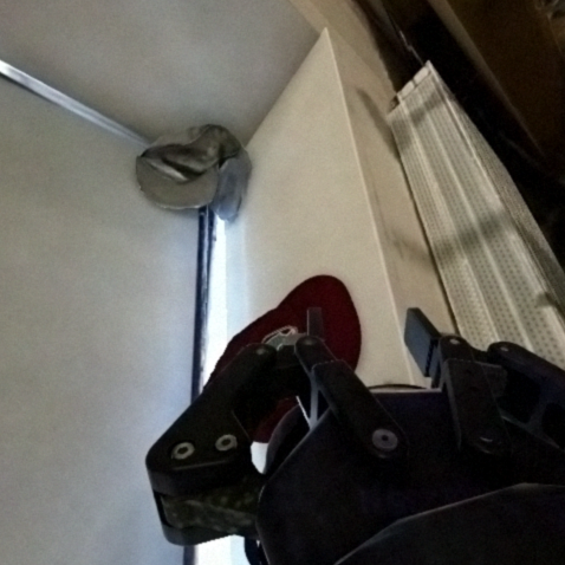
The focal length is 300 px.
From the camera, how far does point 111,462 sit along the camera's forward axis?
445 mm

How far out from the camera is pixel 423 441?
0.070 m

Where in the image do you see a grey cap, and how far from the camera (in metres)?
[182, 157], 0.836 metres

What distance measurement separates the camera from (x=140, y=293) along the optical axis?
24.14 inches

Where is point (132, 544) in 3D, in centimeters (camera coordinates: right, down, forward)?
(-18.2, 34.5, 40.7)

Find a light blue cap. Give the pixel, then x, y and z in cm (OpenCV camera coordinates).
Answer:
(231, 203), at (-9.7, -17.5, 74.2)

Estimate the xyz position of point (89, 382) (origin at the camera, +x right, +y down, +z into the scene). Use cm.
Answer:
(-26.7, 15.2, 48.5)

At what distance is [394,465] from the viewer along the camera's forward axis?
61 millimetres

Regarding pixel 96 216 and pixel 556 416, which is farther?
pixel 96 216

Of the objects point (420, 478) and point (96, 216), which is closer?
point (420, 478)

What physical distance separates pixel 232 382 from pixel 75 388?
47.4 centimetres

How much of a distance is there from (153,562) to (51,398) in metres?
0.255

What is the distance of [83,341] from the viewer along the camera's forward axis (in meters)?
0.513

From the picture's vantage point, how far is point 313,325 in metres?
0.140

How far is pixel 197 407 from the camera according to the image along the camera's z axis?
88mm

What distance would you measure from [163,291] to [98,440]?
0.279 meters

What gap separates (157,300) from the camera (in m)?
0.626

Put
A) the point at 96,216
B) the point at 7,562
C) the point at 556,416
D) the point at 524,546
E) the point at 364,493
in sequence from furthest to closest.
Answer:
the point at 96,216 > the point at 7,562 > the point at 556,416 > the point at 364,493 > the point at 524,546

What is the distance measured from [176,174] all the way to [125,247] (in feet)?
0.869
